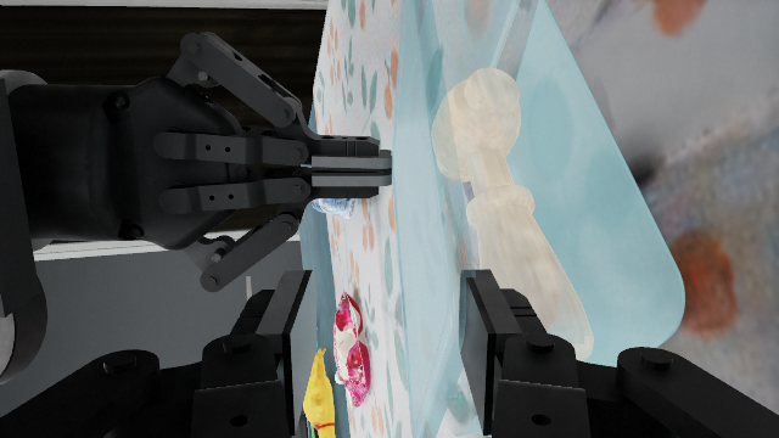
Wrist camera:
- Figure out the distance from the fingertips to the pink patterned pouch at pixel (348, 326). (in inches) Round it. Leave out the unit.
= 18
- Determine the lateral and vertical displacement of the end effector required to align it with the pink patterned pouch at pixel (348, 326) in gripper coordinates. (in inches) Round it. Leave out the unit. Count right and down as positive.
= [-1, 8]
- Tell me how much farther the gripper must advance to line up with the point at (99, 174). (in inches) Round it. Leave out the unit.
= 5
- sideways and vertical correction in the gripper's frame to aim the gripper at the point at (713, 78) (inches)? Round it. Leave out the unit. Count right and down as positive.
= [3, -2]
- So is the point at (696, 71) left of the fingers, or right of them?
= right
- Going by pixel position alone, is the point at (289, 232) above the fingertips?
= yes
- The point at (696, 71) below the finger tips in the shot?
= no
